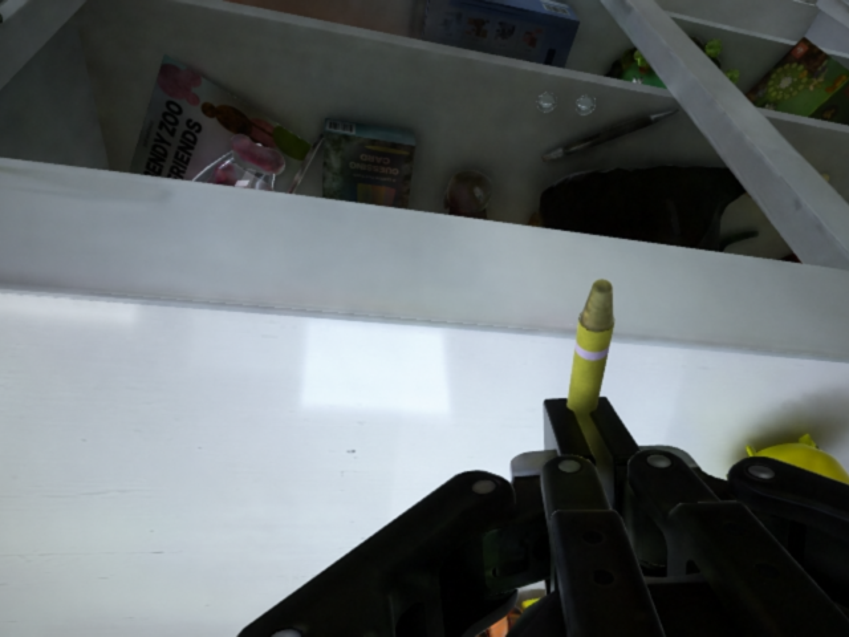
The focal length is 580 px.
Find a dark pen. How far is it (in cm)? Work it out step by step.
Location: (650, 121)
Endpoints: (541, 160), (677, 108)
Size in pixels = √((677 − 541)² + (160 − 108)²) = 146 px
True size ≈ 14.0 cm
Distance = focal length × true size / size in pixels = 580 × 14.0 / 146 = 55.6 cm
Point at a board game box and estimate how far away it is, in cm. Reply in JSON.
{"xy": [787, 92], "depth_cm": 82.0}
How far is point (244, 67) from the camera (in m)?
0.502
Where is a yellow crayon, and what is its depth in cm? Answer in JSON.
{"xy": [596, 325], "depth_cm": 12.7}
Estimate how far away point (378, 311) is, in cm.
18.9
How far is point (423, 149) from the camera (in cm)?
57.7
